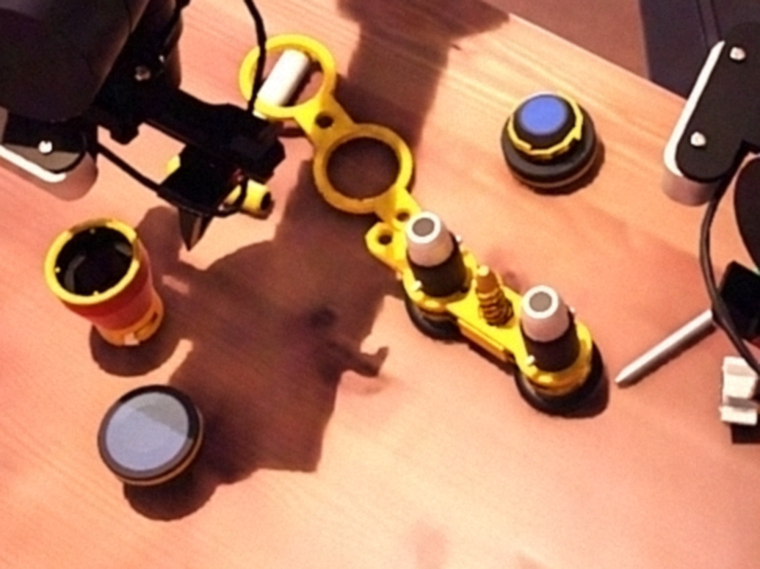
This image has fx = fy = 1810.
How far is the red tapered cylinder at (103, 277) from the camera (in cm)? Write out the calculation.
Actual size ≈ 7.4 cm
Edges: (70, 227), (145, 340)
Size in pixels = √((145 - 70)² + (340 - 227)²) = 136 px
Distance from the camera = focal length · actual size / size in pixels = 1810 · 7.4 / 136 = 98.5 cm
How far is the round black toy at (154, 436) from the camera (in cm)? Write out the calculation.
Actual size ≈ 5.2 cm
Edges: (113, 473), (193, 402)
Size in pixels = √((193 - 113)² + (473 - 402)²) = 107 px
Distance from the camera = focal length · actual size / size in pixels = 1810 · 5.2 / 107 = 88.0 cm
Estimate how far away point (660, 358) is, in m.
0.918
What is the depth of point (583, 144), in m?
0.978
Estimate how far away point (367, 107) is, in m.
1.032
